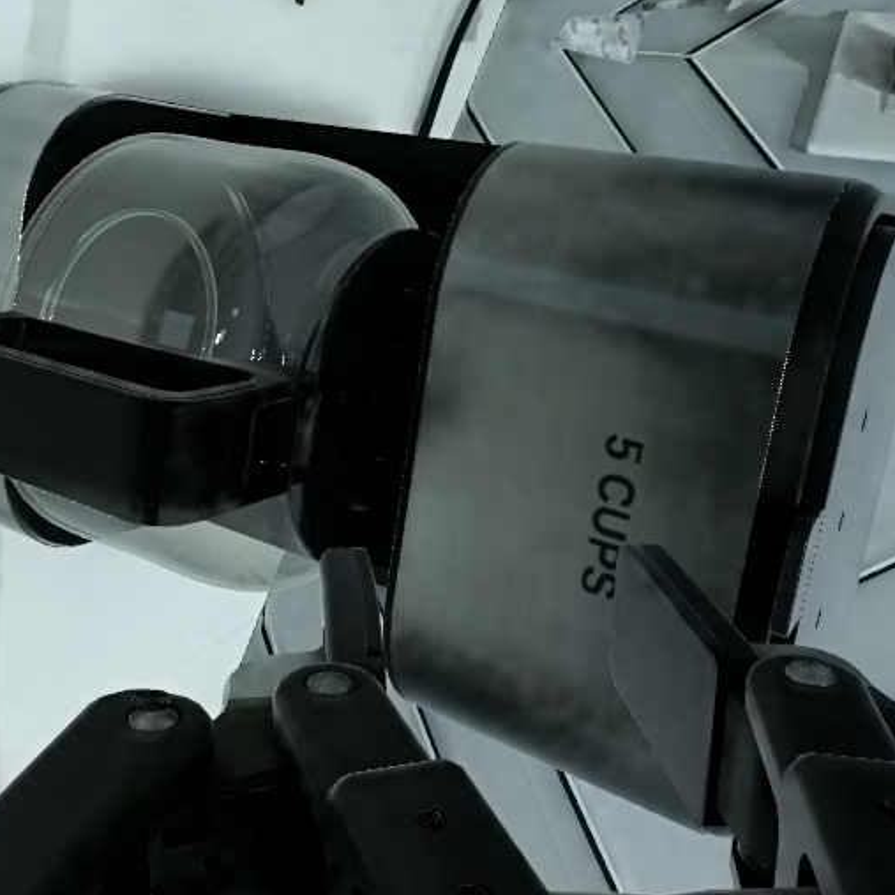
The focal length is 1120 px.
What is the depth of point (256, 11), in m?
0.449
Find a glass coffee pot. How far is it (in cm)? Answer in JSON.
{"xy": [191, 332], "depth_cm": 26.4}
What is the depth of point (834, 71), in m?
0.528
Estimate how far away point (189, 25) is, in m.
0.418
